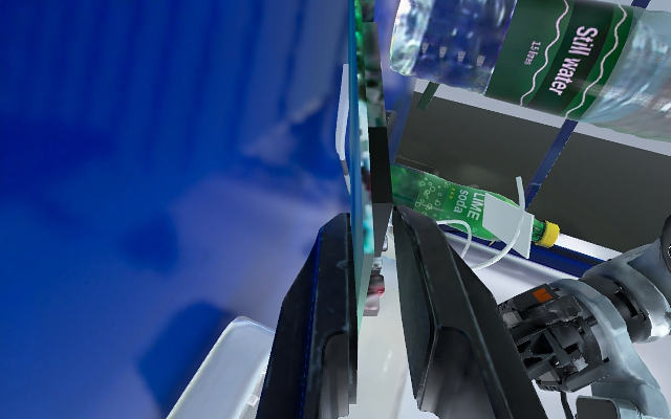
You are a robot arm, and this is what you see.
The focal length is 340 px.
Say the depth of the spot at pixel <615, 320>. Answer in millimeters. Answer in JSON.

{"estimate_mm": 206}

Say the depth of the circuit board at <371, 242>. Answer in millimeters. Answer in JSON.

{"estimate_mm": 53}

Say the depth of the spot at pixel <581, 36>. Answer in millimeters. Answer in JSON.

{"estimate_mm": 234}

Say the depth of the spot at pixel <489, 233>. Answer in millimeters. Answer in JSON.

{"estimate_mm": 441}

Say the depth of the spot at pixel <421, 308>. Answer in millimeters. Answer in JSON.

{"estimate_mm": 64}

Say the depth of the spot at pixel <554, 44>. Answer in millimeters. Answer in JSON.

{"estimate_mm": 240}

